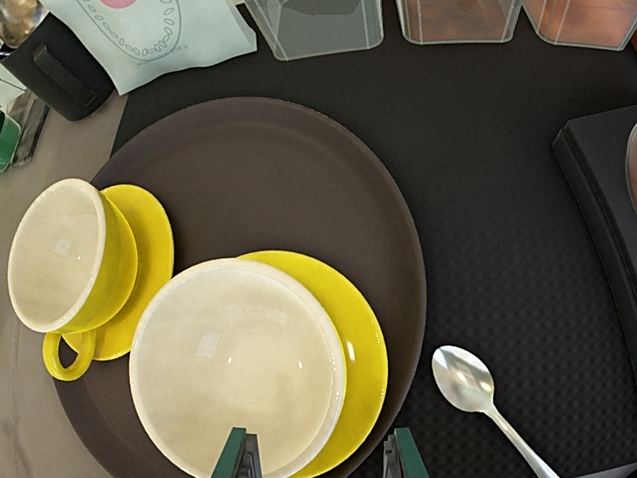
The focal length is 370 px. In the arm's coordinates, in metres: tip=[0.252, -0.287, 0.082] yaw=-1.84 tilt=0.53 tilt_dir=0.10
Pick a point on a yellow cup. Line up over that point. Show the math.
Yellow cup: pixel (233, 323)
Spot straight below the gripper: (353, 420)
Gap right in the picture ≈ -0.062 m
Gap up in the picture ≈ 0.048 m
Picture right, in the arm's axes = (cos(yaw), sin(yaw)) = (cos(-1.84), sin(-1.84)) = (-0.266, -0.964)
Picture up, in the arm's axes = (-sin(yaw), cos(yaw)) = (0.964, -0.266)
Move = gap right × picture right + gap up × picture up = -0.062 × (-0.266, -0.964) + 0.048 × (0.964, -0.266) = (0.063, 0.047) m
Target = tip + move = (0.252, -0.287) + (0.063, 0.047) = (0.315, -0.240) m
Length of the move = √(0.063² + 0.047²) = 0.079 m
Lined up already (within 0.02 m)? 0.079 ≥ 0.02, so no
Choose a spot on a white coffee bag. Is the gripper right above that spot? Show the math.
White coffee bag: pixel (167, 13)
Spot straight below the gripper: (353, 420)
Gap right in the picture ≈ -0.130 m
Gap up in the picture ≈ 0.273 m
Picture right, in the arm's axes = (cos(yaw), sin(yaw)) = (cos(-1.84), sin(-1.84)) = (-0.266, -0.964)
Picture up, in the arm's axes = (-sin(yaw), cos(yaw)) = (0.964, -0.266)
Move = gap right × picture right + gap up × picture up = -0.130 × (-0.266, -0.964) + 0.273 × (0.964, -0.266) = (0.298, 0.053) m
Target = tip + move = (0.252, -0.287) + (0.298, 0.053) = (0.550, -0.234) m
Length of the move = √(0.298² + 0.053²) = 0.303 m
Lined up (within 0.02 m)? 0.303 ≥ 0.02, so no
